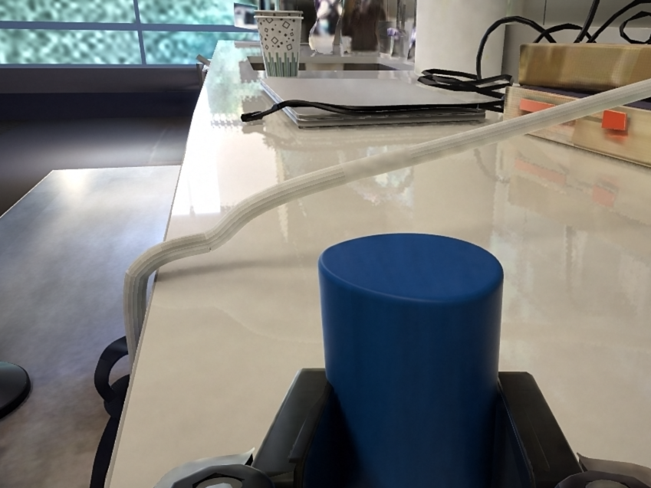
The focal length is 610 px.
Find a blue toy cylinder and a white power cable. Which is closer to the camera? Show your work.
Blue toy cylinder: pixel (422, 453), depth: about 9.0 cm
White power cable: pixel (636, 90), depth: about 33.4 cm
Compare the depths: 9.0 < 33.4
Closer: blue toy cylinder
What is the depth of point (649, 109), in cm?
51.2
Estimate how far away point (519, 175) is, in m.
0.483
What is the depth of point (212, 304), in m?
0.256
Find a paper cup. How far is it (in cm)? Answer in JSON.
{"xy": [279, 32], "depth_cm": 111.4}
